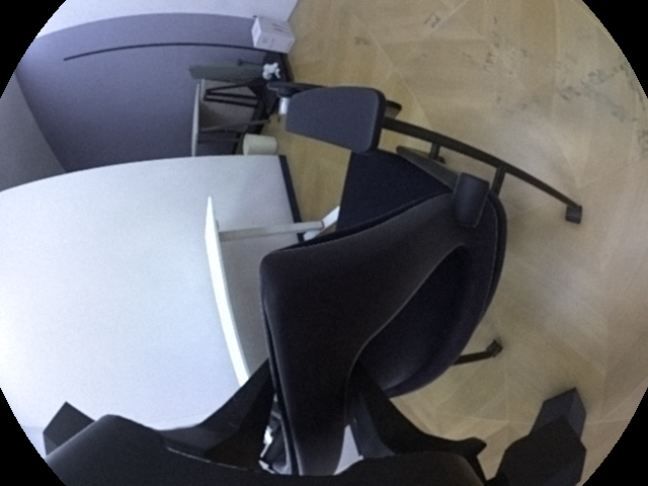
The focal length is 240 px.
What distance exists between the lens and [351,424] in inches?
61.14

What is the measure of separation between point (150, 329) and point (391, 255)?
1582 mm

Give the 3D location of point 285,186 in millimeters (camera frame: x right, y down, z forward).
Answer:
(-310, -447, 1894)

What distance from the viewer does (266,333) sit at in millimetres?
84

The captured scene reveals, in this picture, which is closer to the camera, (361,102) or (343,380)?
(343,380)

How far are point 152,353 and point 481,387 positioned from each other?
5.634 feet

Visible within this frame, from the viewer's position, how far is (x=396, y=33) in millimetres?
821

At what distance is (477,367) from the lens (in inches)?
29.50

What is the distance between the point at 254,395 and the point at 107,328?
1645 millimetres

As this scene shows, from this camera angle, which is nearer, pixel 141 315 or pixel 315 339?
pixel 315 339

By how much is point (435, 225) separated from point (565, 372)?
2.833ft

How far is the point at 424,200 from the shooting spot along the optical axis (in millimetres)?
219

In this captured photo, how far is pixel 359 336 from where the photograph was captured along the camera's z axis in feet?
0.34

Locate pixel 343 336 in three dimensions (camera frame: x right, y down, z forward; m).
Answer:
(0.008, 0.038, 0.094)

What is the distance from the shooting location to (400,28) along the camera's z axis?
793 millimetres

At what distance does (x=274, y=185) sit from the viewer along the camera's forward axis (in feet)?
6.08
